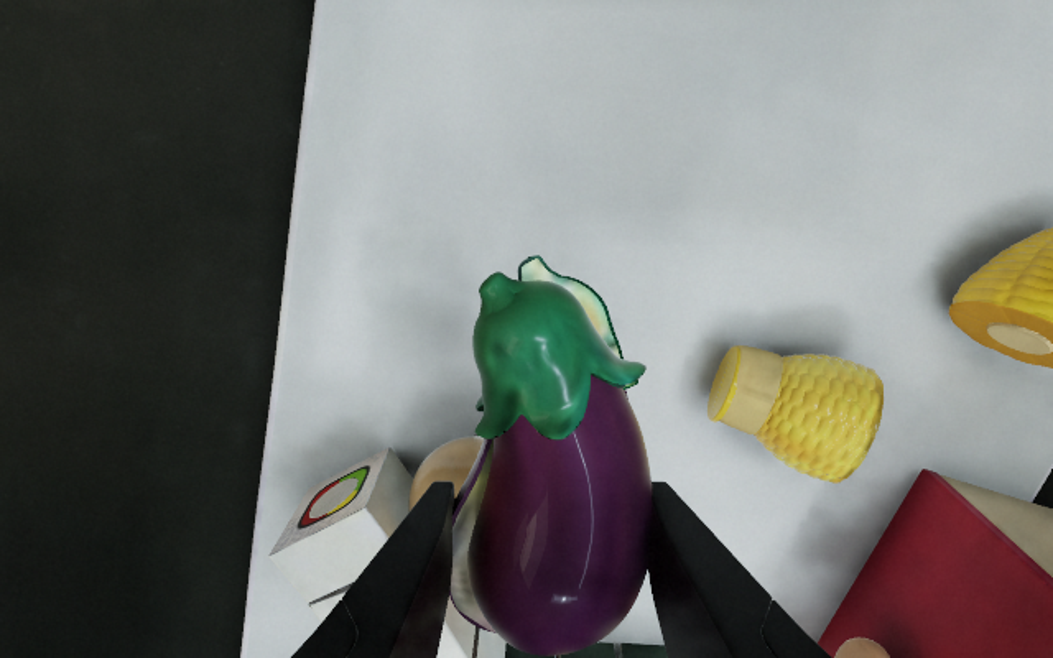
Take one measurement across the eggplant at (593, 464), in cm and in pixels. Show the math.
Actual size ≈ 2.9 cm
Edges: (492, 463), (649, 466)
Size in the image = √((649 − 492)² + (466 − 463)²) = 157 px
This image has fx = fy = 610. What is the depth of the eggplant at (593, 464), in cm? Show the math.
Depth = focal length × actual size ÷ size in the image = 610 × 2.9 ÷ 157 = 11.3 cm
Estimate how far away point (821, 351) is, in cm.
20.3
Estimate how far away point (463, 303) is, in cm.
19.9
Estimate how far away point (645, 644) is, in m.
0.244
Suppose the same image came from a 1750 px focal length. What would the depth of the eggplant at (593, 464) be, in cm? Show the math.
Depth = focal length × actual size ÷ size in the image = 1750 × 2.9 ÷ 157 = 32.3 cm
